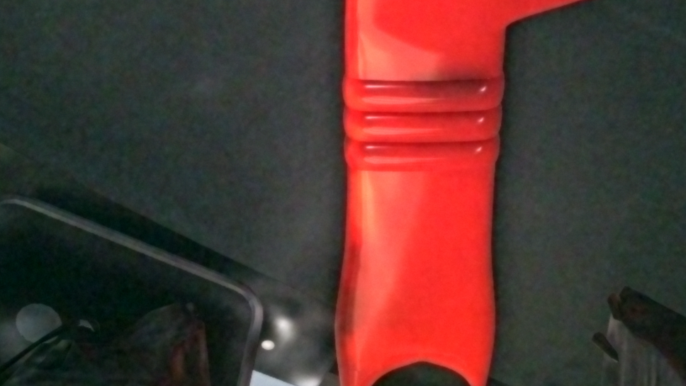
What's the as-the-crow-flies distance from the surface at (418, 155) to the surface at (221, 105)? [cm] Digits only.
2.9
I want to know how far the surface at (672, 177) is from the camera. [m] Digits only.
0.164
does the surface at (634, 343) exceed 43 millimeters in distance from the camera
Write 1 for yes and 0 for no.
1
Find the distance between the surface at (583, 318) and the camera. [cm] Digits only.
18.1
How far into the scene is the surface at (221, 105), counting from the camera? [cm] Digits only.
15.8
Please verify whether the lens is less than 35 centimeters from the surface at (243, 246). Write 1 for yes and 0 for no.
1
